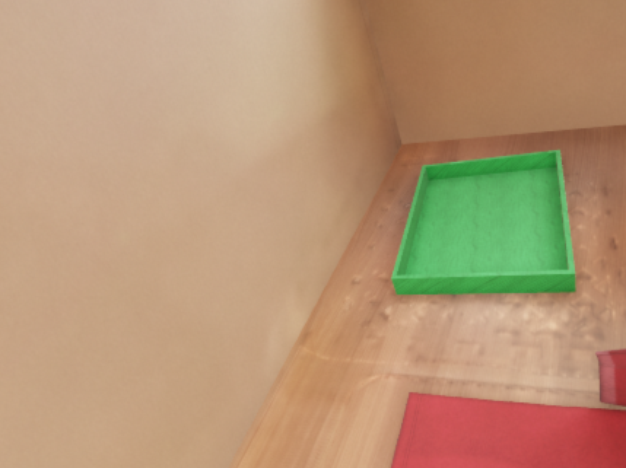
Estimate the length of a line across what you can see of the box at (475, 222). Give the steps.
True size ≈ 27.9 cm
Edges: (405, 223), (568, 221)
Size in pixels = √((568 − 405)² + (223 − 221)²) = 163 px
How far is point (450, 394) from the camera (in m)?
0.63
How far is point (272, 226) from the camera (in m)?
0.73
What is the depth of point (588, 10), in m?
0.90
